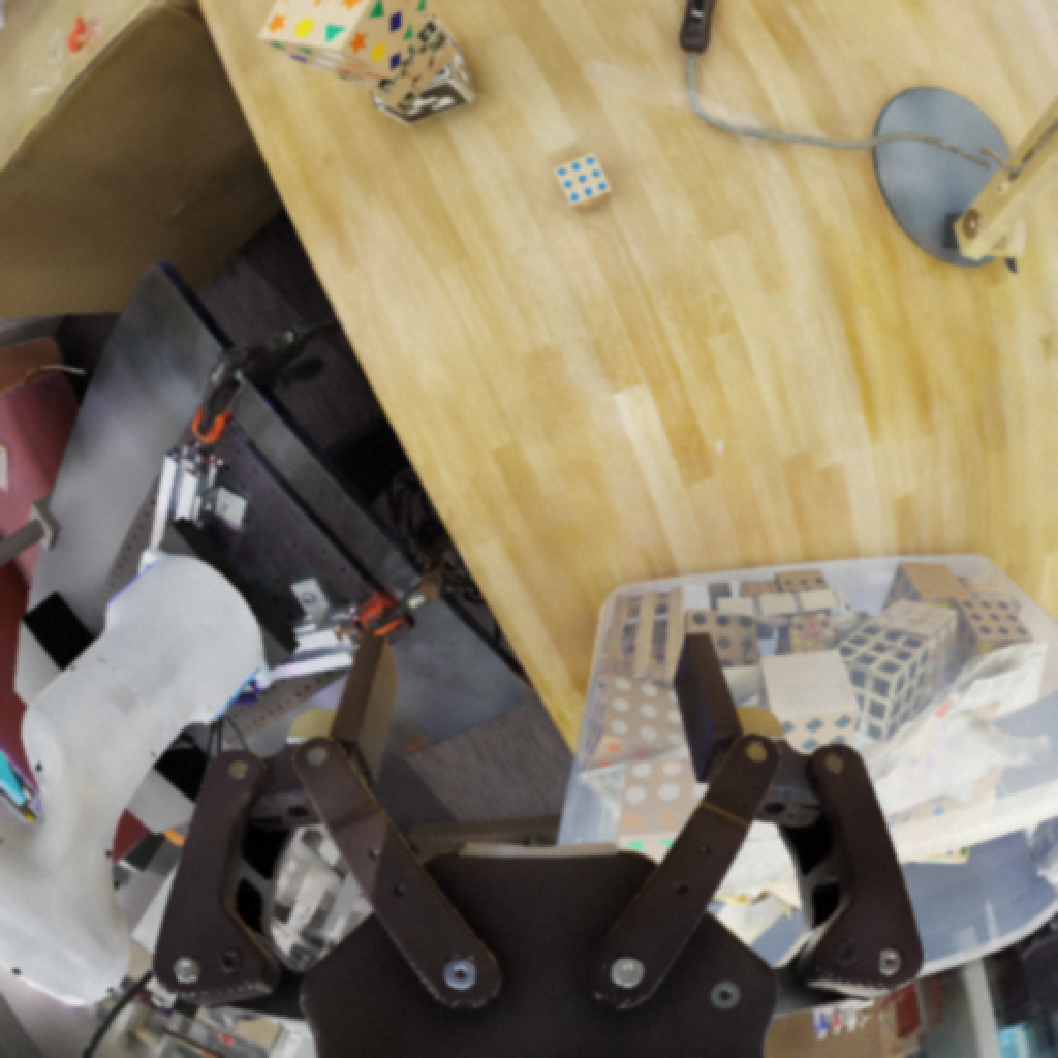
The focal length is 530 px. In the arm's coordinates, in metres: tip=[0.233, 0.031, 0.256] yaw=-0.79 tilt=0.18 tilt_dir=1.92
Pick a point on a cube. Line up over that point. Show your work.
Cube: at (432, 60)
Where the gripper would land: (590, 411)
Error right in the picture ~ -0.095 m
Error up in the picture ~ 0.248 m
Picture right, in the arm's axes = (cos(yaw), sin(yaw)) = (cos(-0.79), sin(-0.79)) = (0.704, -0.710)
Picture up, in the arm's axes = (-sin(yaw), cos(yaw)) = (0.710, 0.704)
Move = error right * picture right + error up * picture up = -0.095 * (0.704, -0.710) + 0.248 * (0.710, 0.704) = (0.109, 0.242) m
Goal = tip + move = (0.233, 0.031) + (0.109, 0.242) = (0.342, 0.273) m
Length of the move = sqrt(0.109**2 + 0.242**2) = 0.265 m
Lined up to begin with (within 0.02 m)? 0.265 >= 0.02, so no
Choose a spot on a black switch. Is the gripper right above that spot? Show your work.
Black switch: at (689, 32)
Where the gripper would land: (590, 411)
Error right in the picture ~ 0.066 m
Error up in the picture ~ 0.294 m
Picture right, in the arm's axes = (cos(yaw), sin(yaw)) = (cos(-0.79), sin(-0.79)) = (0.704, -0.710)
Picture up, in the arm's axes = (-sin(yaw), cos(yaw)) = (0.710, 0.704)
Move = error right * picture right + error up * picture up = 0.066 * (0.704, -0.710) + 0.294 * (0.710, 0.704) = (0.255, 0.160) m
Goal = tip + move = (0.233, 0.031) + (0.255, 0.160) = (0.488, 0.191) m
Length of the move = sqrt(0.255**2 + 0.160**2) = 0.301 m
Lined up (within 0.02 m)? 0.301 >= 0.02, so no
